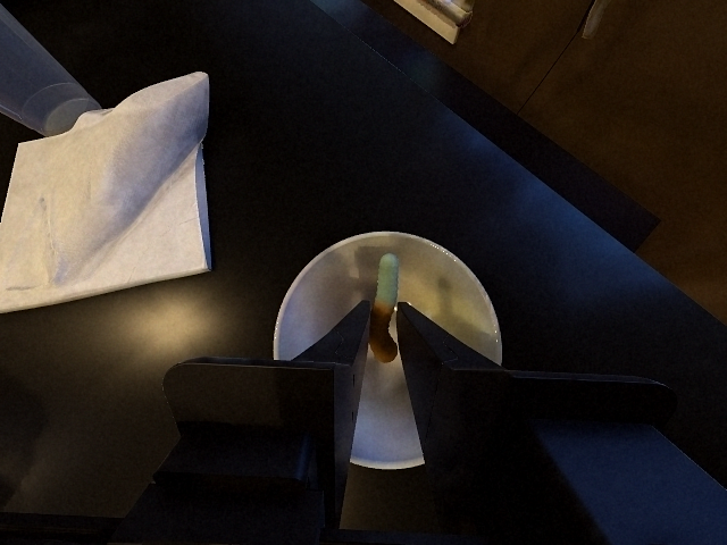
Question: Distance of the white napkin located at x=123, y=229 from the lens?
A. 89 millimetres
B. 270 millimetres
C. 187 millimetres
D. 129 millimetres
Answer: C

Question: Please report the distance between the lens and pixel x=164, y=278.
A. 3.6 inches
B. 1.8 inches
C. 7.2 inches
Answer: C

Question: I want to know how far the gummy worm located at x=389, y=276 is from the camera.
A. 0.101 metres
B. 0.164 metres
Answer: A

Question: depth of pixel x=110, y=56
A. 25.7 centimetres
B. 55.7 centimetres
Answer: A

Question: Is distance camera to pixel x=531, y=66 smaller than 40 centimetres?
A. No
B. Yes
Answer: A

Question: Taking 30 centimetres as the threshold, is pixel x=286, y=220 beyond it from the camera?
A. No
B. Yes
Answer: A

